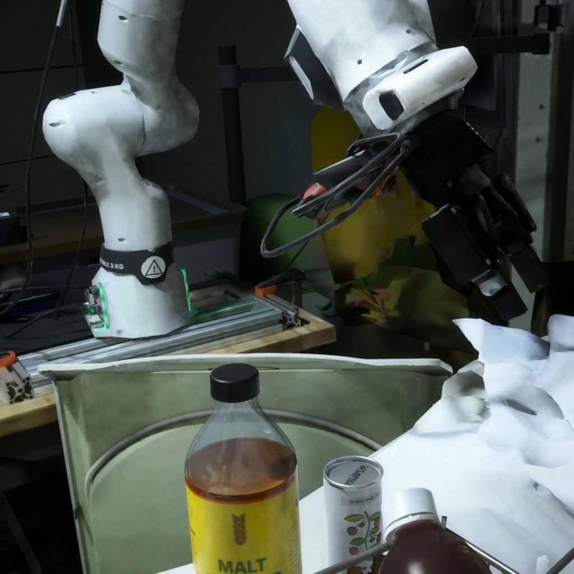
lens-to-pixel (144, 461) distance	111.0 cm
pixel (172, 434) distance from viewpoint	109.5 cm
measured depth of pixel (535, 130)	209.7 cm
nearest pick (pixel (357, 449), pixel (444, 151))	Pixel (444, 151)
